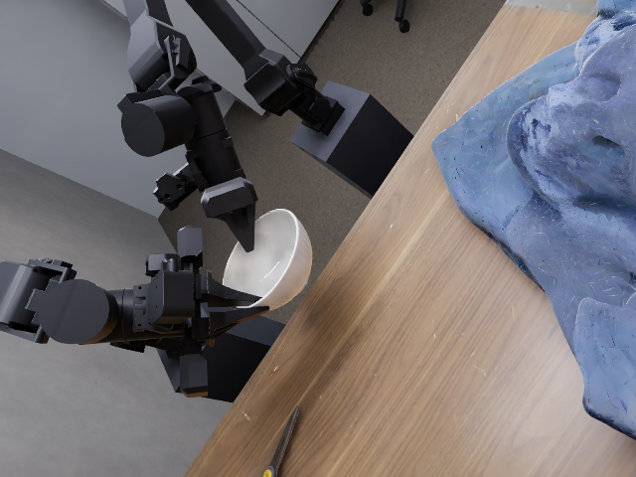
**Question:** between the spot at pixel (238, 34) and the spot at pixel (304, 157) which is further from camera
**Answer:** spot at pixel (304, 157)

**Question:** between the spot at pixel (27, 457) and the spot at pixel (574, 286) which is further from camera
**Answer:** spot at pixel (27, 457)

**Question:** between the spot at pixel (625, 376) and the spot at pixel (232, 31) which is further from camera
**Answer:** spot at pixel (232, 31)

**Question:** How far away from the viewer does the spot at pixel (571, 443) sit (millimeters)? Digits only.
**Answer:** 429

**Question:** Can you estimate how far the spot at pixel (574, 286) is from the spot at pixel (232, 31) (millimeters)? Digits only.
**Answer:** 604

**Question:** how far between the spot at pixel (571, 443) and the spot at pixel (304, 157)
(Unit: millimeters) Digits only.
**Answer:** 2114

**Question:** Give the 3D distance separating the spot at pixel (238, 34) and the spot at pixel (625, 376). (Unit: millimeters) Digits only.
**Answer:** 675

